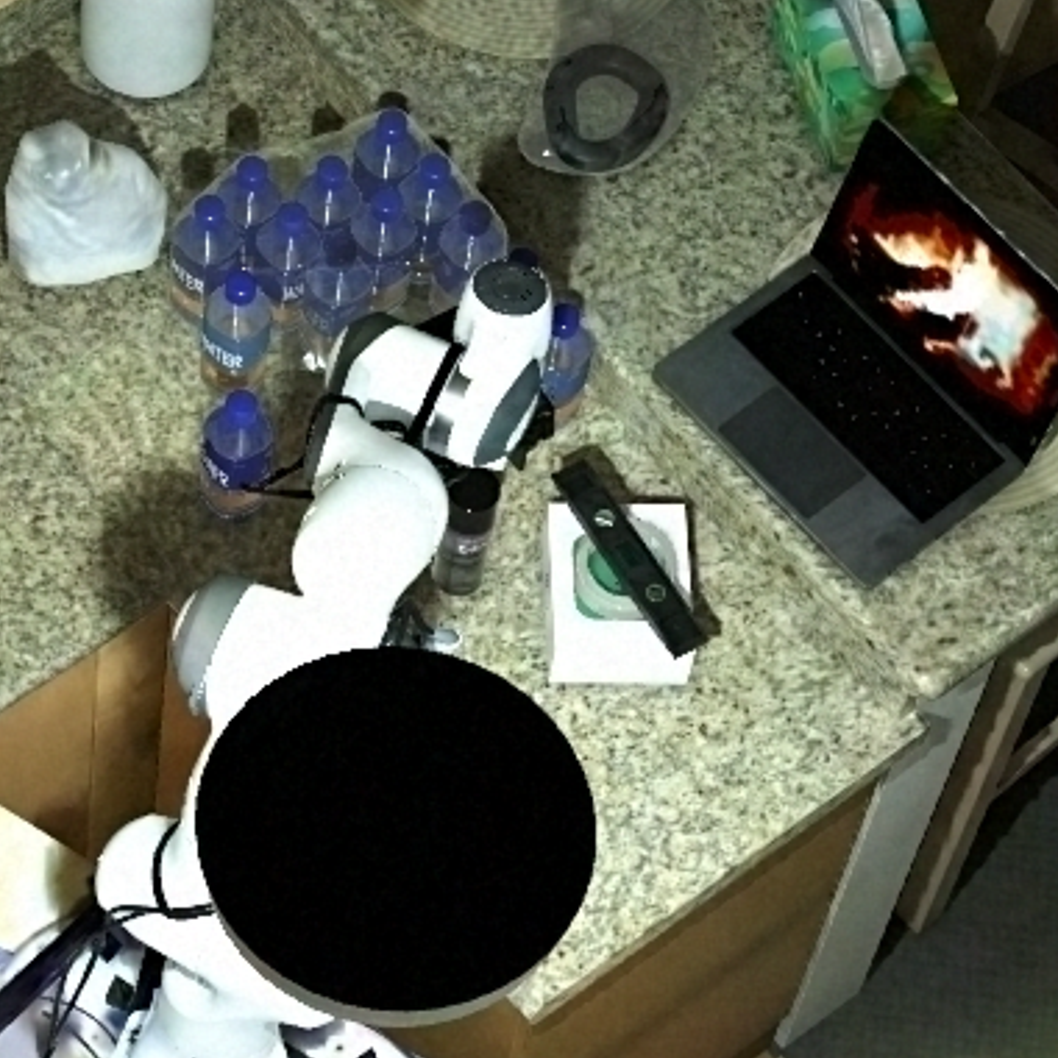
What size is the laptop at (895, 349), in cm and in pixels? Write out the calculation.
Actual span ≈ 33.9 cm
Edge pixels: (761, 489), (1005, 236)
Apparent span = √((1005 − 761)² + (489 − 236)²) = 351 px
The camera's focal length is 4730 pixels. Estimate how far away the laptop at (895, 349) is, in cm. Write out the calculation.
Distance = focal length × actual span ÷ apparent span = 4730 × 33.9 ÷ 351 = 456.8 cm
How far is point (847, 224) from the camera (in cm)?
463.5
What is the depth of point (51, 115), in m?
4.865
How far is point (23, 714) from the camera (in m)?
4.715
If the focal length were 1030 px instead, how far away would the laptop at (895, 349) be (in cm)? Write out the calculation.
Distance = focal length × actual span ÷ apparent span = 1030 × 33.9 ÷ 351 = 99.5 cm
